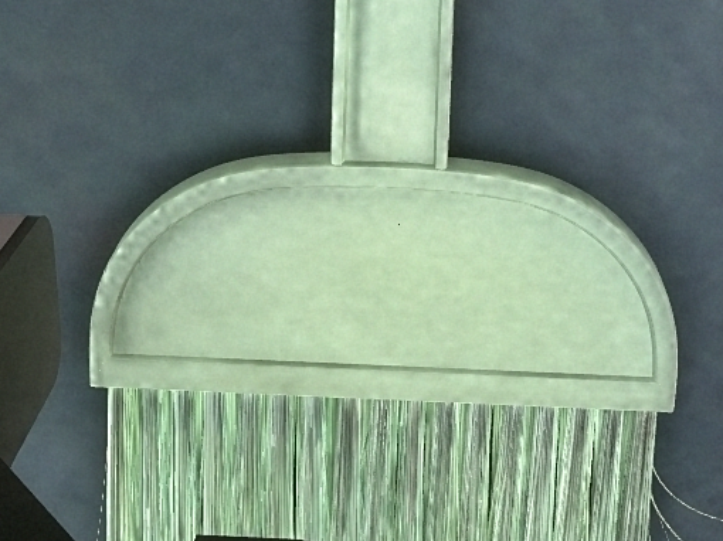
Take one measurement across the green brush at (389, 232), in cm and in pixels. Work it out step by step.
Actual size ~ 9.7 cm
Opposite edges: (124, 232), (633, 232)
Apparent size = 633 - 124 = 509 px
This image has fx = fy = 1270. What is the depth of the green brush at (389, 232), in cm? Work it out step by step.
Depth = focal length * actual size / apparent size = 1270 * 9.7 / 509 = 24.2 cm
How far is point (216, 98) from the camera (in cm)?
24.3
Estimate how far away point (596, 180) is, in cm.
24.7
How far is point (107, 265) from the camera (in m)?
0.25
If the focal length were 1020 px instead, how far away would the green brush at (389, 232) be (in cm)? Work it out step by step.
Depth = focal length * actual size / apparent size = 1020 * 9.7 / 509 = 19.4 cm
